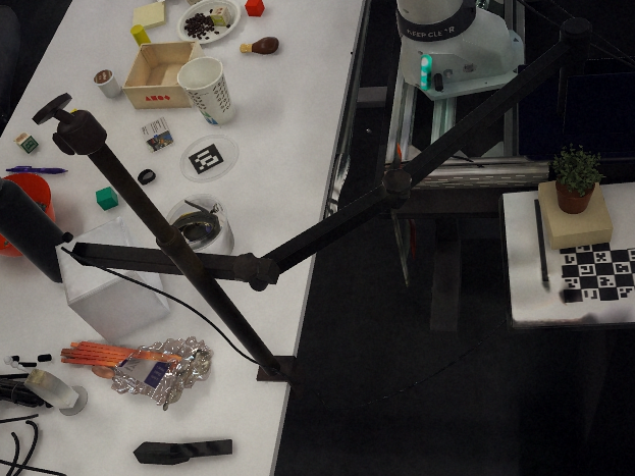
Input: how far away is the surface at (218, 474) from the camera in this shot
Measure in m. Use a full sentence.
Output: Along the camera's viewing axis, the surface at (218, 474) is 0.96 m out.
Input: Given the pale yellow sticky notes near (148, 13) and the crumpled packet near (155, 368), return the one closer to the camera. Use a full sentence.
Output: Of the crumpled packet near (155, 368) and the pale yellow sticky notes near (148, 13), the one nearer the lens is the crumpled packet.
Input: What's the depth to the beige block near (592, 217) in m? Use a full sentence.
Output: The depth of the beige block near (592, 217) is 1.00 m.
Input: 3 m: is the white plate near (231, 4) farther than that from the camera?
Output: No
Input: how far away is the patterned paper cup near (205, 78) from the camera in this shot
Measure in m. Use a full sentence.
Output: The depth of the patterned paper cup near (205, 78) is 1.33 m.
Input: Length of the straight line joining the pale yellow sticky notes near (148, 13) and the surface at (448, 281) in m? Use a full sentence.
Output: Taking depth into account, the pale yellow sticky notes near (148, 13) and the surface at (448, 281) are 0.95 m apart.
